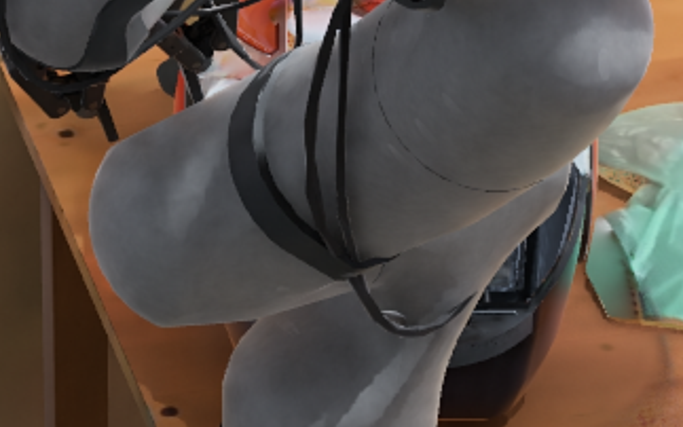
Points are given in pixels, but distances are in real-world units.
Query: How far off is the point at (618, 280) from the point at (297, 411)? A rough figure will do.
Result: About 2 feet
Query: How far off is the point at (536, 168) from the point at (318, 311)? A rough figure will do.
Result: About 1 foot
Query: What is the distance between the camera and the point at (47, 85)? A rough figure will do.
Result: About 7 feet
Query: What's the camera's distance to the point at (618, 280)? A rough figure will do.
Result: About 9 feet
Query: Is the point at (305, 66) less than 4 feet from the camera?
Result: Nope
